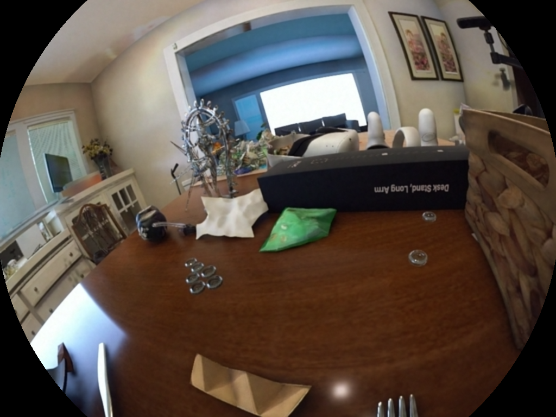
Depth to the point at <474, 190>, please. Answer in a sentence. Answer: The point at <474, 190> appears at a camera distance of 13 cm.
Depth to the tan zigzag strip near <245, 385>, please. Answer in a sentence. Answer: The tan zigzag strip near <245, 385> appears at a camera distance of 7 cm.
Depth to the point at <475, 127>, please. Answer in a sentence. Answer: The point at <475, 127> appears at a camera distance of 10 cm.
Depth to the white vr controller near <379, 135>, please. Answer in a sentence. Answer: The white vr controller near <379, 135> appears at a camera distance of 36 cm.
Depth to the white crumpled paper near <238, 221>, please. Answer in a sentence. Answer: The white crumpled paper near <238, 221> appears at a camera distance of 28 cm.
Depth to the metal ornament near <205, 144>, please. Answer in a sentence. Answer: The metal ornament near <205, 144> appears at a camera distance of 33 cm.
How far does the point at <139, 366> lie from the point of view of this shot? Answer in a sentence. Answer: From the lens, the point at <139, 366> is about 10 cm away.
